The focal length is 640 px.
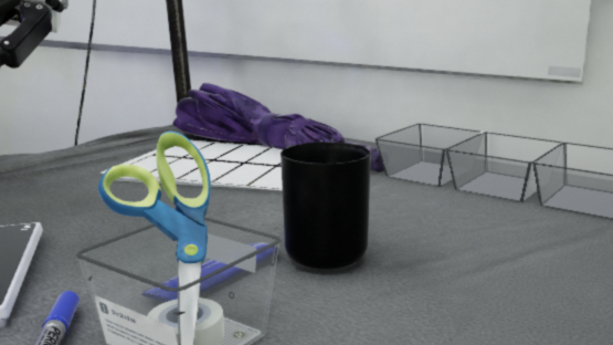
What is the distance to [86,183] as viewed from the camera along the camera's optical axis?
867mm

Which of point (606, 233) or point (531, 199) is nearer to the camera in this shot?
point (606, 233)

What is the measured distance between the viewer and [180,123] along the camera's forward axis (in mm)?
1085

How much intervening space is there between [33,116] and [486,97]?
1.26 m

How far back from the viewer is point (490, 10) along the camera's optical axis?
2.935 ft

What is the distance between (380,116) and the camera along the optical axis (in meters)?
1.05

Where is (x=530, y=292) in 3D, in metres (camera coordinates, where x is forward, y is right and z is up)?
(0.532, 0.192, -0.103)

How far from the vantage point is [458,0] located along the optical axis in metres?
0.92

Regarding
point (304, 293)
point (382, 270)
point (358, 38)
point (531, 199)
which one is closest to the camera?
point (304, 293)

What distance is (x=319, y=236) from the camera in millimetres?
563

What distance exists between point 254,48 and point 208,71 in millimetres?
139

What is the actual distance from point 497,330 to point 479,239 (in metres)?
0.18

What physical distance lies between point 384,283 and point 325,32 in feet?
2.05

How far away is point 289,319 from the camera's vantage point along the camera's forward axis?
500 mm

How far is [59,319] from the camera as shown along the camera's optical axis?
47.7 cm

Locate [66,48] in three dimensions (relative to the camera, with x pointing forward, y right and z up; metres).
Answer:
(1.565, -0.565, 0.294)
